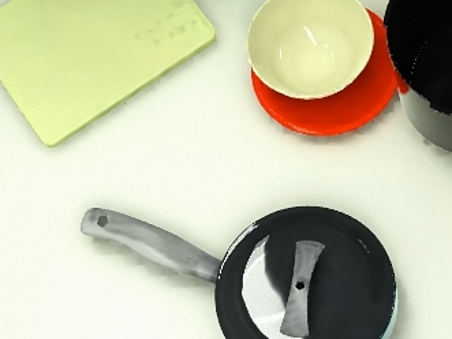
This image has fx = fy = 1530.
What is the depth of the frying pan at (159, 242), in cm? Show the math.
Real size ≈ 2.3 cm
Edges: (145, 259), (159, 226)
Size in pixels = √((159 − 145)² + (259 − 226)²) = 36 px
Distance from the camera = focal length × real size ÷ size in pixels = 1530 × 2.3 ÷ 36 = 97.7 cm
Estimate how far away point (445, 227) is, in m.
0.97
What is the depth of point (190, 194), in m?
1.00
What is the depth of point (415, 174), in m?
0.99
